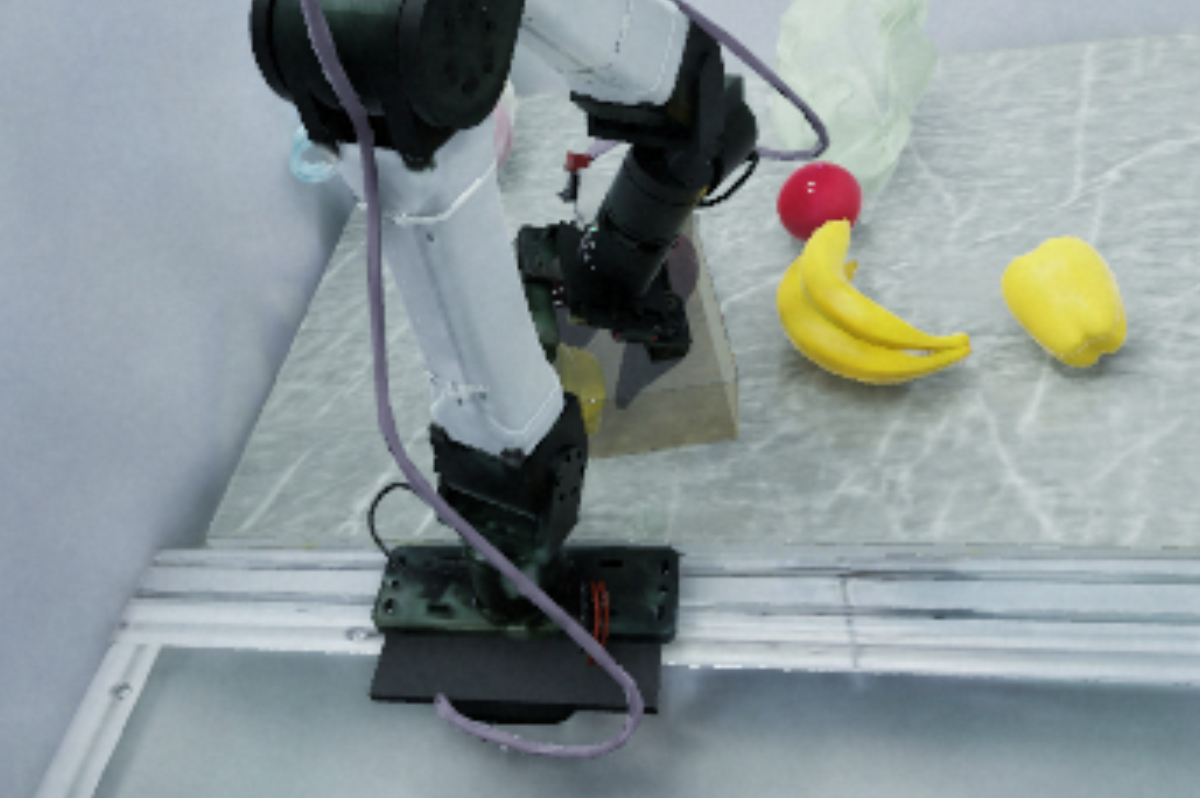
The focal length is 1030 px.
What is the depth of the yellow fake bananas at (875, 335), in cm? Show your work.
True size ≈ 13.0 cm
Endpoints: (797, 259), (918, 377)
Apparent size = √((918 − 797)² + (377 − 259)²) = 169 px
Distance from the camera = focal length × true size ÷ apparent size = 1030 × 13.0 ÷ 169 = 79.2 cm
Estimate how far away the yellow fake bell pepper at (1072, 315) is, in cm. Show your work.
True size ≈ 9.0 cm
Endpoints: (1039, 248), (1094, 359)
Apparent size = √((1094 − 1039)² + (359 − 248)²) = 124 px
Distance from the camera = focal length × true size ÷ apparent size = 1030 × 9.0 ÷ 124 = 74.8 cm
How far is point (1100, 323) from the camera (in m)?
0.718
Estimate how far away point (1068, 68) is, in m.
1.071
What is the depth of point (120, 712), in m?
0.684
